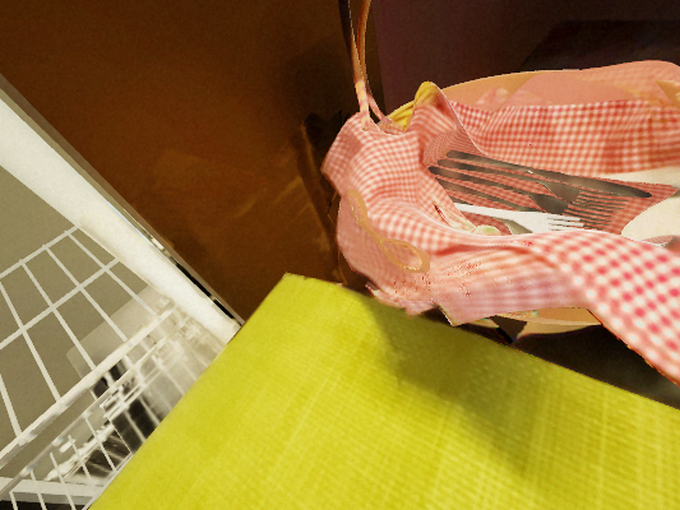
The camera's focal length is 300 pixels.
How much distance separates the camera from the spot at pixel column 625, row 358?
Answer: Its depth is about 7.9 inches.
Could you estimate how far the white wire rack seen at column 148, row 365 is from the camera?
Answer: Approximately 19.0 inches.
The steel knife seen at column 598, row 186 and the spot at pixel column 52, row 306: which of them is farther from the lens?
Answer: The more distant is the spot at pixel column 52, row 306.
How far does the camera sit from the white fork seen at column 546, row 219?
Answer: About 10.0 inches from the camera.
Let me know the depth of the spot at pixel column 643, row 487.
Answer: The spot at pixel column 643, row 487 sits about 6.2 inches away.
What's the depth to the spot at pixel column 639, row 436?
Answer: Roughly 6.7 inches.
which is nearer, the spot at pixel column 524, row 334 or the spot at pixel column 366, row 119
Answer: The spot at pixel column 524, row 334 is closer.
